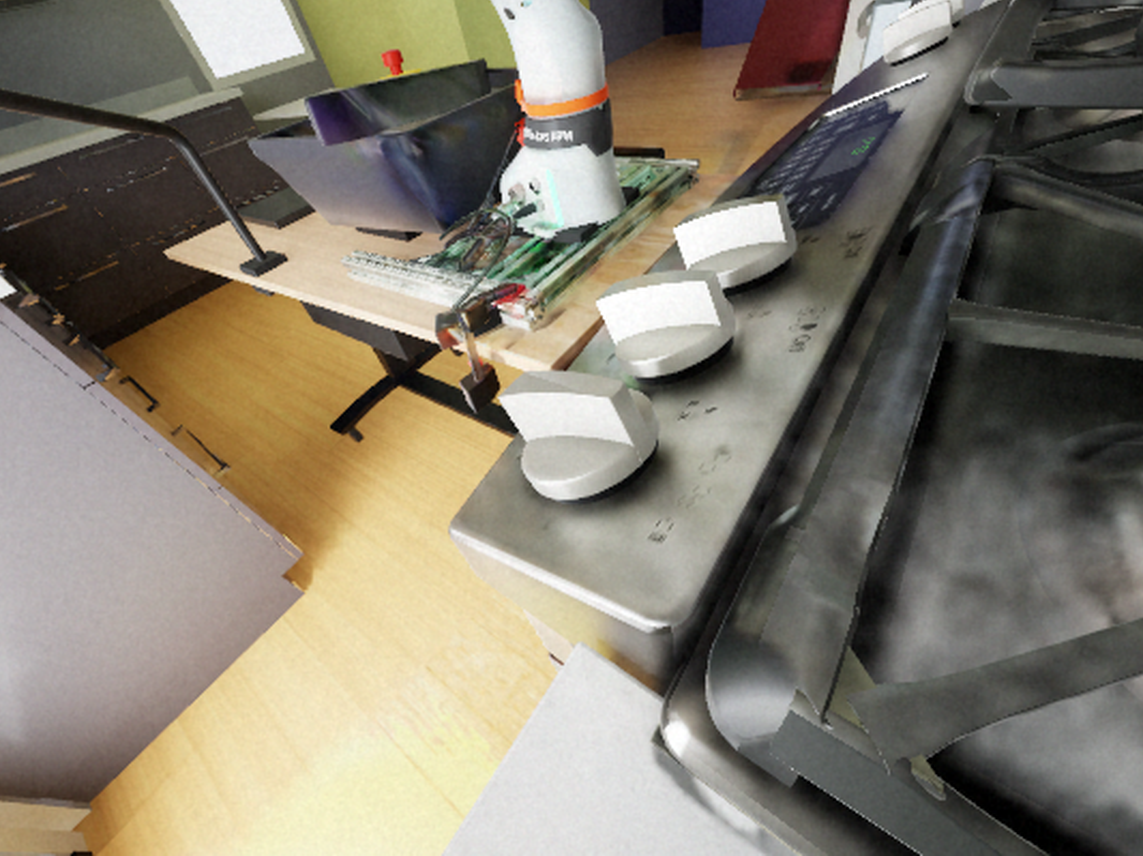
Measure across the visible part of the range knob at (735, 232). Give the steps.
Actual size ≈ 4.6 cm
Endpoints: (725, 201), (754, 289)
Apparent size = √((754 - 725)² + (289 - 201)²) = 93 px
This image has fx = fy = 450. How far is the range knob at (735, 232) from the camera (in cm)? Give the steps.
Depth = focal length · actual size / apparent size = 450 · 4.6 / 93 = 22.3 cm
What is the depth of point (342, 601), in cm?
119.4
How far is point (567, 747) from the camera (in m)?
0.121
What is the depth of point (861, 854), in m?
0.090
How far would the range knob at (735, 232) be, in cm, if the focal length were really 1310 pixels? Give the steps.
Depth = focal length · actual size / apparent size = 1310 · 4.6 / 93 = 64.8 cm
